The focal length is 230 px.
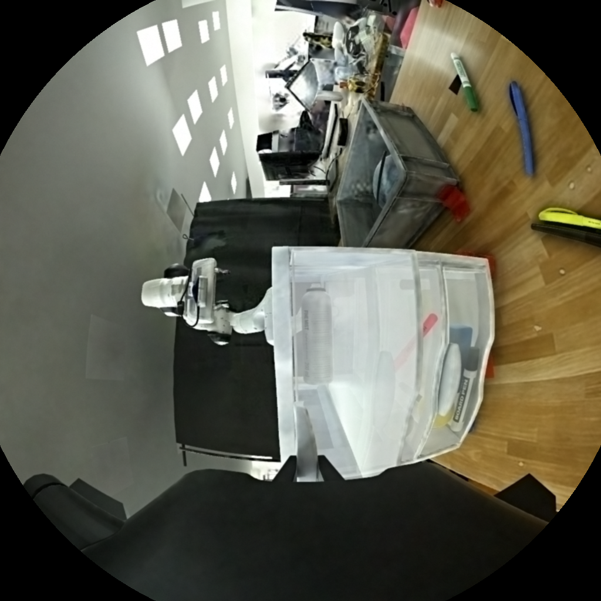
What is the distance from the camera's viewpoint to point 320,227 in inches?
59.84

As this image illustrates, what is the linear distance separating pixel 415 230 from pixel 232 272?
113.1cm

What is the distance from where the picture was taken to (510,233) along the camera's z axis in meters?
0.206

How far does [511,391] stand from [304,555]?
14.04 inches

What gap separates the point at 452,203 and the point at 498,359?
0.268m

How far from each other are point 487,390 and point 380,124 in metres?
0.481

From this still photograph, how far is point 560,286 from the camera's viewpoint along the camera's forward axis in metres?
0.134

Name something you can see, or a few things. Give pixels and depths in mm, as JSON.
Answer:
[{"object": "blue pen", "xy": [526, 171], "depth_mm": 146}, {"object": "small red bracket", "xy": [455, 201], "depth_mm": 311}, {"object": "black pen", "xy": [543, 229], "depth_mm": 145}, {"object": "white box", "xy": [404, 367], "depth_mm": 116}]

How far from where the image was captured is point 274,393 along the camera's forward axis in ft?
3.802

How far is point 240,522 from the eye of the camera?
14 millimetres

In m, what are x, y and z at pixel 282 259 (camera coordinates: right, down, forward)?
(-0.016, -0.036, 0.196)

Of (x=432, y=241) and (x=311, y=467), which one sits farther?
(x=432, y=241)

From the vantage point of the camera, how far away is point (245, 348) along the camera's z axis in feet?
4.009

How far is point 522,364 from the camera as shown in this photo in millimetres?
188

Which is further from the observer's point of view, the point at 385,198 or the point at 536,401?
the point at 385,198

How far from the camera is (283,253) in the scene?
0.647 ft

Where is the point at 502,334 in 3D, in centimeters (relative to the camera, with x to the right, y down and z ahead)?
(28.1, 4.7, 23.1)

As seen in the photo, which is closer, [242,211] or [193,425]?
[193,425]
